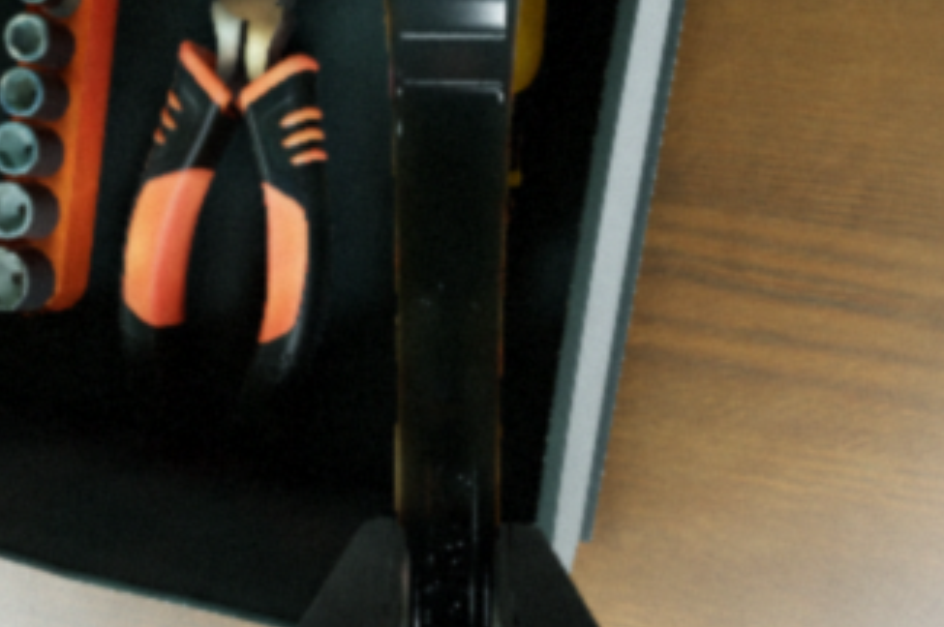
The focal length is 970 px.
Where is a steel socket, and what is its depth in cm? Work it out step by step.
Location: (4, 285)
Edge pixels: (8, 247), (14, 310)
Size in the image = sqrt((14 - 8)**2 + (310 - 247)**2) = 63 px
True size ~ 1.5 cm
Distance from the camera = focal length * true size / size in the image = 970 * 1.5 / 63 = 23.1 cm
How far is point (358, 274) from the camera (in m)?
0.24
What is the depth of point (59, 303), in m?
0.24
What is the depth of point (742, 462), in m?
0.23
